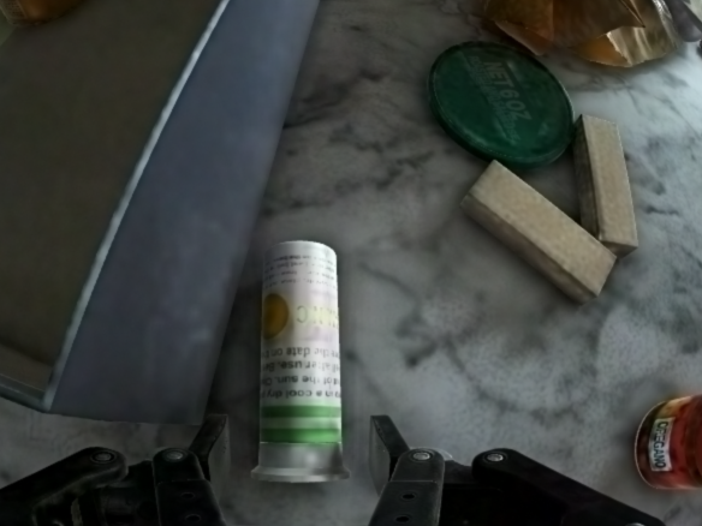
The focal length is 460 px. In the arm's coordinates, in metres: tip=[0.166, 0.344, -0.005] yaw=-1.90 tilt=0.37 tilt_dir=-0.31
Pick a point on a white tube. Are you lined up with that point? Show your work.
White tube: pixel (303, 269)
Where the gripper would land: (299, 437)
Gap right in the image ≈ 0.002 m
Gap up in the image ≈ 0.060 m
Image right, in the arm's axes = (cos(yaw), sin(yaw)) = (cos(-1.90), sin(-1.90)) = (-0.323, -0.946)
Image up, in the arm's axes = (-sin(yaw), cos(yaw)) = (0.946, -0.323)
Move = gap right × image right + gap up × image up = 0.002 × (-0.323, -0.946) + 0.060 × (0.946, -0.323) = (0.056, -0.021) m
New position = tip + move = (0.166, 0.344) + (0.056, -0.021) = (0.222, 0.323) m
Distance to move = √(0.056² + (-0.021)²) = 0.060 m
Lined up (within 0.02 m)? 0.060 ≥ 0.02, so no
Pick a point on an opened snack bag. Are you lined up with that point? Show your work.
Opened snack bag: pixel (565, 3)
Where the gripper would land: (299, 437)
Gap right in the image ≈ 0.159 m
Gap up in the image ≈ 0.216 m
Image right, in the arm's axes = (cos(yaw), sin(yaw)) = (cos(-1.90), sin(-1.90)) = (-0.323, -0.946)
Image up, in the arm's axes = (-sin(yaw), cos(yaw)) = (0.946, -0.323)
Move = gap right × image right + gap up × image up = 0.159 × (-0.323, -0.946) + 0.216 × (0.946, -0.323) = (0.153, -0.220) m
New position = tip + move = (0.166, 0.344) + (0.153, -0.220) = (0.319, 0.124) m
Distance to move = √(0.153² + (-0.220)²) = 0.268 m
Lined up (within 0.02 m)? 0.268 ≥ 0.02, so no
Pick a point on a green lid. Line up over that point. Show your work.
Green lid: pixel (481, 95)
Where the gripper would land: (299, 437)
Gap right in the image ≈ 0.097 m
Gap up in the image ≈ 0.163 m
Image right, in the arm's axes = (cos(yaw), sin(yaw)) = (cos(-1.90), sin(-1.90)) = (-0.323, -0.946)
Image up, in the arm's axes = (-sin(yaw), cos(yaw)) = (0.946, -0.323)
Move = gap right × image right + gap up × image up = 0.097 × (-0.323, -0.946) + 0.163 × (0.946, -0.323) = (0.123, -0.144) m
New position = tip + move = (0.166, 0.344) + (0.123, -0.144) = (0.289, 0.200) m
Distance to move = √(0.123² + (-0.144)²) = 0.189 m
Lined up to begin with (within 0.02 m)? 0.189 ≥ 0.02, so no
